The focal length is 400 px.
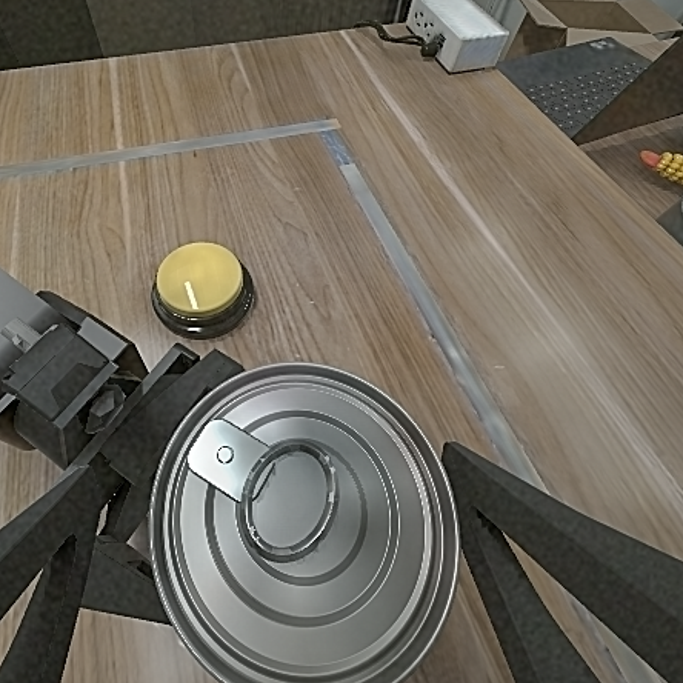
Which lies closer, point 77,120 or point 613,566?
point 613,566

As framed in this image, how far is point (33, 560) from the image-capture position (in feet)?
0.224

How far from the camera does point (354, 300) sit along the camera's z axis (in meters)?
0.365

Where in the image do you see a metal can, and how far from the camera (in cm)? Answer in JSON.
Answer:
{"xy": [268, 600], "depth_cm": 8.6}

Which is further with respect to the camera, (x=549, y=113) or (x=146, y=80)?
(x=549, y=113)

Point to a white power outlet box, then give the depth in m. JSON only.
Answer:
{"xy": [480, 36], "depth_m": 0.523}

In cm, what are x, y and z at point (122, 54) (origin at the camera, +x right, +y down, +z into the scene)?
(-85.7, -111.6, 129.6)

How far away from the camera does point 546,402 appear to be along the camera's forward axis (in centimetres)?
35.6

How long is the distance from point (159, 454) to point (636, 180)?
0.712 meters

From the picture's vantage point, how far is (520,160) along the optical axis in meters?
0.489

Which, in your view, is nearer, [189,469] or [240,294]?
[189,469]

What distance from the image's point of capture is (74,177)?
1.210 ft

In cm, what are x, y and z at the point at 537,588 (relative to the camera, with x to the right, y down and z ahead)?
(10.9, 14.6, 29.6)

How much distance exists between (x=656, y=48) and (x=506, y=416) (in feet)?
2.917

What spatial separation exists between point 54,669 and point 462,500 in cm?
9.3

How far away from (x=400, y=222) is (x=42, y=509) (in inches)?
15.50

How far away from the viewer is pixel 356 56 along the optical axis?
0.549m

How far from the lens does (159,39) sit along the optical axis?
1311 millimetres

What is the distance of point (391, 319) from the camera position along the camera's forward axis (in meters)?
0.363
